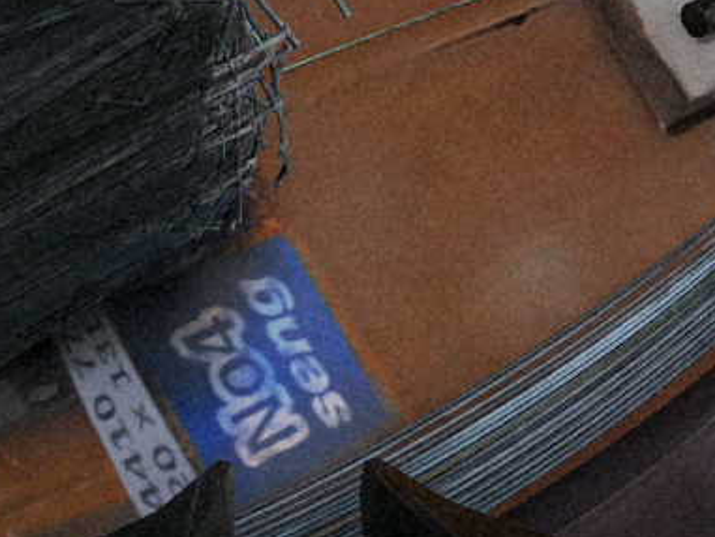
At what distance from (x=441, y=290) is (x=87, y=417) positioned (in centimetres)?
15.2

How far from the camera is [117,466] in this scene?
0.238 m

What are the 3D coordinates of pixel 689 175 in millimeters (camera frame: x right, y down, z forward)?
(165, -40, 292)

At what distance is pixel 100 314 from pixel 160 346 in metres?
0.028

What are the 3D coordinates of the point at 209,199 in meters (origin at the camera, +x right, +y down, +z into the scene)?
(-0.051, -0.023, 0.218)

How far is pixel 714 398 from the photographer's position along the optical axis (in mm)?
229

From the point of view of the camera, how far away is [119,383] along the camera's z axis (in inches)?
9.66

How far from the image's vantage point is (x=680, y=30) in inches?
10.93

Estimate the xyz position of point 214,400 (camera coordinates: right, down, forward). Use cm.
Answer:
(-5.5, 5.3, 24.8)

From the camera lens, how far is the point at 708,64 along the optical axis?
275mm

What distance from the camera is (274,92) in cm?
19.3

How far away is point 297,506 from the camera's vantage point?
0.788 ft

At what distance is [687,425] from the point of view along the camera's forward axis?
0.221m

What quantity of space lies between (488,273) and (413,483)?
0.605ft

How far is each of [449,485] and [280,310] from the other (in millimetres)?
96

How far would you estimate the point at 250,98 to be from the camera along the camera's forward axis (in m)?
0.187

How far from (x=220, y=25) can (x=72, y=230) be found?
0.079 m
